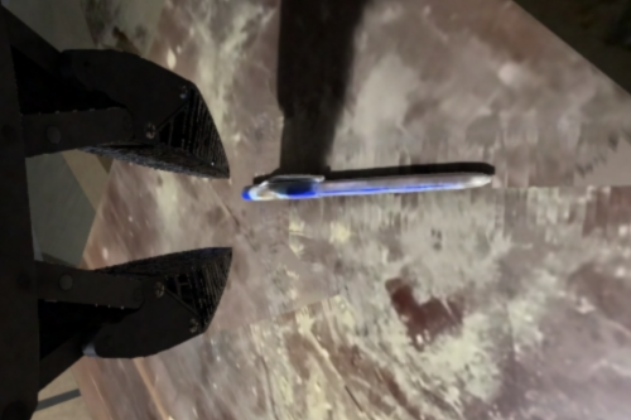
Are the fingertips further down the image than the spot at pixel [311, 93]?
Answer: yes
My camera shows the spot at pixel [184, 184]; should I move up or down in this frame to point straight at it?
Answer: up
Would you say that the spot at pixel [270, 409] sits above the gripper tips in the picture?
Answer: no
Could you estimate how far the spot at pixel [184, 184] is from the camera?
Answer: around 30.2 centimetres
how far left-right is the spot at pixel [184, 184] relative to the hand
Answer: 7.4 centimetres to the left
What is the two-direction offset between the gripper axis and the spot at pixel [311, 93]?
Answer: 3.4 centimetres to the right, 6.1 centimetres up
